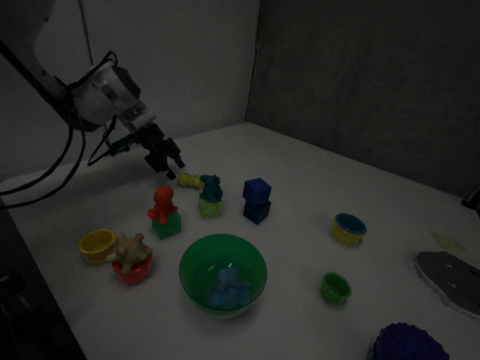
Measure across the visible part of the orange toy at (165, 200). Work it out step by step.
Real size ≈ 8.2 cm
Opposite edges: (158, 221), (171, 187)
Size in the image = √((171 - 158)² + (221 - 187)²) = 36 px
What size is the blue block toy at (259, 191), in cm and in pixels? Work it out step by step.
Real size ≈ 8.6 cm
Opposite edges: (242, 195), (271, 189)
Size in the image = √((271 - 242)² + (195 - 189)²) = 30 px
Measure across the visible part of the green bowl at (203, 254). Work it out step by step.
Real size ≈ 15.2 cm
Opposite edges: (192, 304), (251, 244)
Size in the image = √((251 - 192)² + (304 - 244)²) = 84 px
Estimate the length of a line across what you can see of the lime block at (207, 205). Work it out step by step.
Real size ≈ 6.5 cm
Opposite edges: (198, 205), (221, 206)
Size in the image = √((221 - 198)² + (206 - 205)²) = 23 px
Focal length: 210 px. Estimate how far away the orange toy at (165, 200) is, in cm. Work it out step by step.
Distance = focal length · real size / size in the image = 210 · 8.2 / 36 = 47.8 cm
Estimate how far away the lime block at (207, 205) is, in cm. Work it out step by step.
Distance = focal length · real size / size in the image = 210 · 6.5 / 23 = 59.3 cm
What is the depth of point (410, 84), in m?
0.885
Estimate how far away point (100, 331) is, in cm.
33.1
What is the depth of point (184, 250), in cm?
48.3
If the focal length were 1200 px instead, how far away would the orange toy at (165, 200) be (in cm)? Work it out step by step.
Distance = focal length · real size / size in the image = 1200 · 8.2 / 36 = 273.3 cm
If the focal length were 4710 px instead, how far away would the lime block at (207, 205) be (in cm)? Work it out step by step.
Distance = focal length · real size / size in the image = 4710 · 6.5 / 23 = 1331.1 cm
